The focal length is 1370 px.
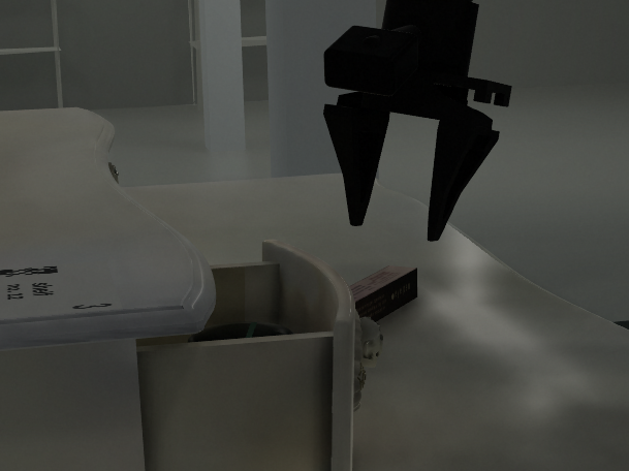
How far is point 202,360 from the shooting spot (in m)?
0.56

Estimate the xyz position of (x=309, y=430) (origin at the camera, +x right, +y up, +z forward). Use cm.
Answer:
(-0.2, -8.2, 57.4)

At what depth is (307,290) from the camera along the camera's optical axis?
0.67 metres

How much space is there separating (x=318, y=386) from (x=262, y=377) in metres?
0.02

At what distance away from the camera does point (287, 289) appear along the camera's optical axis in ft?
2.29

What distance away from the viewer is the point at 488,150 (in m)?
0.85

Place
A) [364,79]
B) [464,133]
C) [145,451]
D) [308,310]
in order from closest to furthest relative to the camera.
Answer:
[145,451], [308,310], [364,79], [464,133]

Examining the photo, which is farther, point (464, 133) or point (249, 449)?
point (464, 133)

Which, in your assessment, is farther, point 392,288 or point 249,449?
point 392,288

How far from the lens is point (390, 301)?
871 mm

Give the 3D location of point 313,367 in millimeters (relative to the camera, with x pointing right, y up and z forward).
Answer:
(0, -55, 569)

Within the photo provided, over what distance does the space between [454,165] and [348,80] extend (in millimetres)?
98

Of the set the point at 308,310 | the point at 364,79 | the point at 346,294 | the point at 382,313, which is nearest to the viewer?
the point at 346,294

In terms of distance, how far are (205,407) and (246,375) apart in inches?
0.84

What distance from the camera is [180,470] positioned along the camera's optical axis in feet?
1.85

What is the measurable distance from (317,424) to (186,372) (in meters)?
0.06

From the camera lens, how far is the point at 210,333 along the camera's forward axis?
66.5 cm

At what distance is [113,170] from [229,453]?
0.62 metres

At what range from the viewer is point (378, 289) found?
85.2 centimetres

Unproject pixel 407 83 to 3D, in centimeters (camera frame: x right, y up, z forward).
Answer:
(5.5, 9.1, 81.3)

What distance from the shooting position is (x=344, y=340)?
0.56 m

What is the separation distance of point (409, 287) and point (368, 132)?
10.6 cm

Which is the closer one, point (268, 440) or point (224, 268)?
point (268, 440)
